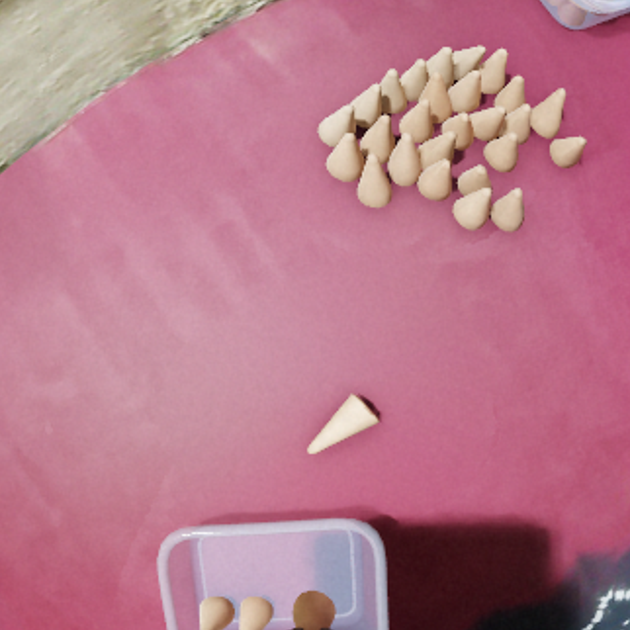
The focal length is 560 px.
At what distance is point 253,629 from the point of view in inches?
9.24

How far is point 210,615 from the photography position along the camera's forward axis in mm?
241

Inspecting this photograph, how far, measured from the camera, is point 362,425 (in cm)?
26.2

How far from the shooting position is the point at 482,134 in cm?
28.1

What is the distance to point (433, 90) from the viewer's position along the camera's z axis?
263 mm

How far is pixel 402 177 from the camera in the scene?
0.276 metres

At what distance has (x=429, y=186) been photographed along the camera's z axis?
272mm

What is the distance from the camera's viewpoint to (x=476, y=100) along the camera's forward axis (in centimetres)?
28.0

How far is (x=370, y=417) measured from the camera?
0.850ft
